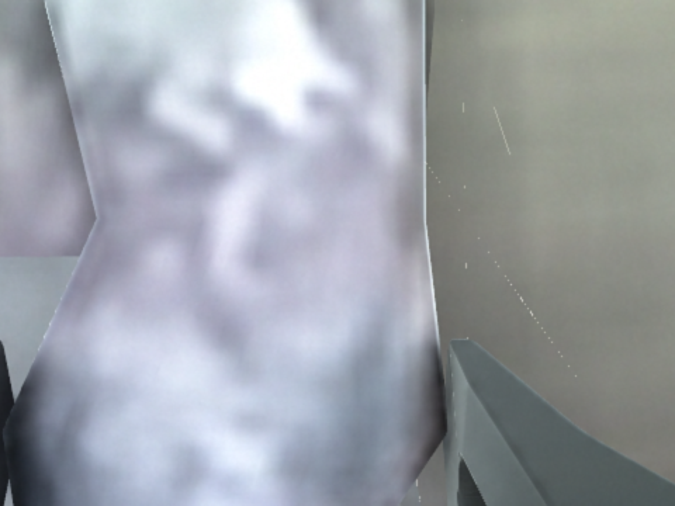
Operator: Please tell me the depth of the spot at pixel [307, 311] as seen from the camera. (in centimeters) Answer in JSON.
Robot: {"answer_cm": 11.8}
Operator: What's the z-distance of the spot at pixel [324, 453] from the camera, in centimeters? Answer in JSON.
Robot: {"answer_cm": 11.8}
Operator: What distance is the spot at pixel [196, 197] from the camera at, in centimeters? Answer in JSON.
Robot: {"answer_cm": 11.8}
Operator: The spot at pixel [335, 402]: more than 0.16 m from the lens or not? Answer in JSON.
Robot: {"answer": false}
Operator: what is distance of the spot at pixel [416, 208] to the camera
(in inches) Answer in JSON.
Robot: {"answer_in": 4.8}
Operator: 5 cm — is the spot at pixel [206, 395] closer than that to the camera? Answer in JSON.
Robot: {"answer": false}
